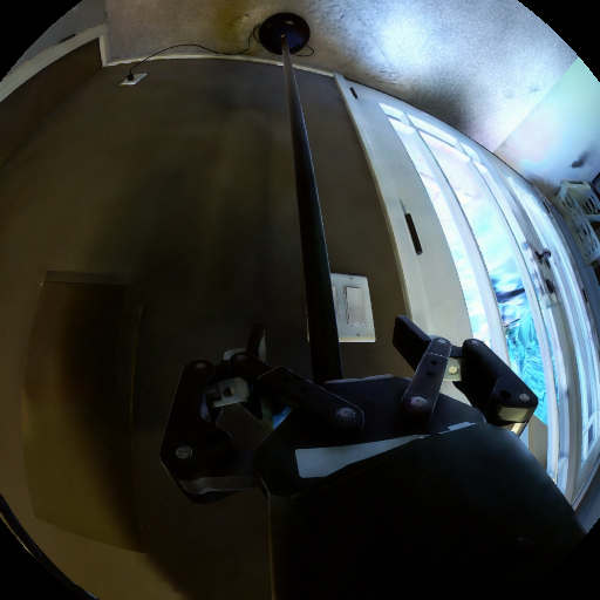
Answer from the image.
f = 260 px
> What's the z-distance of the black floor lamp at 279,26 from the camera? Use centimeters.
about 60.7 centimeters
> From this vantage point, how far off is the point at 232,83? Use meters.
about 0.613 meters
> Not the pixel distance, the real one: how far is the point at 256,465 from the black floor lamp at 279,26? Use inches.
about 50.7 inches
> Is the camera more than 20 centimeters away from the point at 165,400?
yes
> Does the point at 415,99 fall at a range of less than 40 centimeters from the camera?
no
